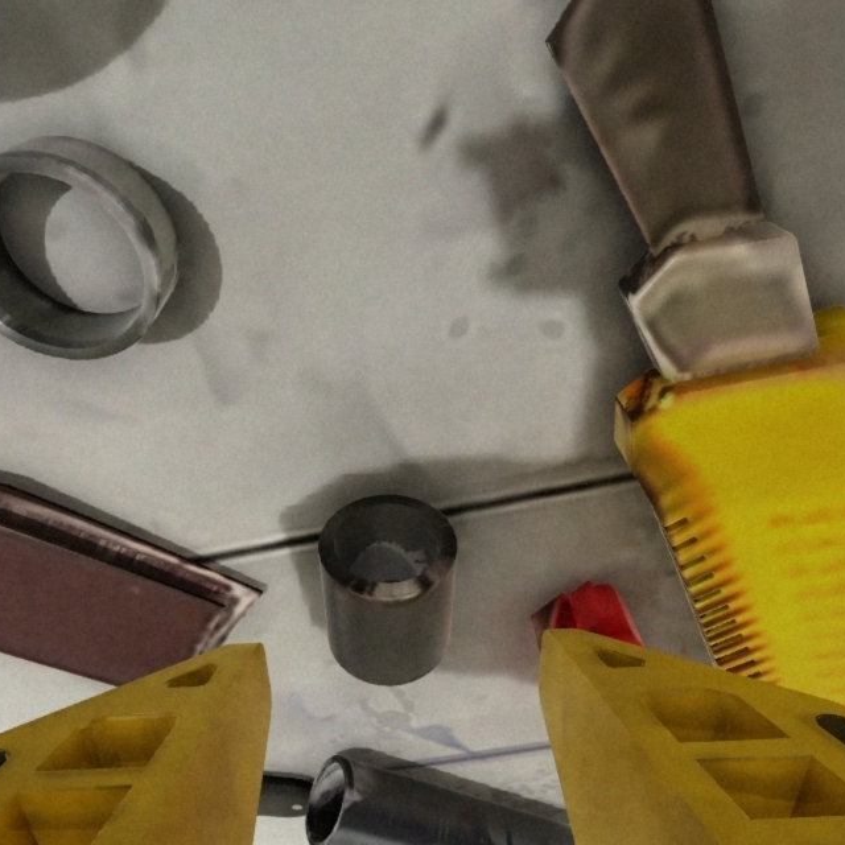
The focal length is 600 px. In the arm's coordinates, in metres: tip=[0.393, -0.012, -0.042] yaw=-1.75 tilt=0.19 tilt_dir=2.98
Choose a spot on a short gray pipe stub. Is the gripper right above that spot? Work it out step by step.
Short gray pipe stub: pixel (398, 625)
Where the gripper would land: (401, 621)
Gap right in the image ≈ 0.000 m
Gap up in the image ≈ -0.001 m
Image right, in the arm's axes = (cos(yaw), sin(yaw)) = (cos(-1.75), sin(-1.75)) = (-0.178, -0.984)
Image up, in the arm's axes = (-sin(yaw), cos(yaw)) = (0.984, -0.178)
Move = gap right × image right + gap up × image up = 0.000 × (-0.178, -0.984) + (-0.001) × (0.984, -0.178) = (-0.001, 0.000) m
Goal = tip + move = (0.393, -0.012) + (-0.001, 0.000) = (0.392, -0.012) m
Distance to move = √((-0.001)² + 0.000²) = 0.001 m
Lined up (within 0.02 m)? 0.001 < 0.02, so yes
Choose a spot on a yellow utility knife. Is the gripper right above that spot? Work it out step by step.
Yellow utility knife: pixel (774, 473)
Where the gripper would land: (401, 621)
Gap right in the image ≈ 0.063 m
Gap up in the image ≈ 0.019 m
Image right, in the arm's axes = (cos(yaw), sin(yaw)) = (cos(-1.75), sin(-1.75)) = (-0.178, -0.984)
Image up, in the arm's axes = (-sin(yaw), cos(yaw)) = (0.984, -0.178)
Move = gap right × image right + gap up × image up = 0.063 × (-0.178, -0.984) + 0.019 × (0.984, -0.178) = (0.007, -0.065) m
Goal = tip + move = (0.393, -0.012) + (0.007, -0.065) = (0.400, -0.077) m
Distance to move = √(0.007² + (-0.065)²) = 0.065 m
Lined up (within 0.02 m)? 0.065 ≥ 0.02, so no
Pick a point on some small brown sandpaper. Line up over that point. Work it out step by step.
Small brown sandpaper: pixel (127, 598)
Where the gripper would land: (401, 621)
Gap right in the image ≈ -0.055 m
Gap up in the image ≈ -0.014 m (measured in the arm's xy plane; from this camera angle, the point appears above the landing spot)
Image right, in the arm's axes = (cos(yaw), sin(yaw)) = (cos(-1.75), sin(-1.75)) = (-0.178, -0.984)
Image up, in the arm's axes = (-sin(yaw), cos(yaw)) = (0.984, -0.178)
Move = gap right × image right + gap up × image up = -0.055 × (-0.178, -0.984) + (-0.014) × (0.984, -0.178) = (-0.004, 0.057) m
Goal = tip + move = (0.393, -0.012) + (-0.004, 0.057) = (0.389, 0.045) m
Distance to move = √((-0.004)² + 0.057²) = 0.057 m
Lined up already (within 0.02 m)? 0.057 ≥ 0.02, so no
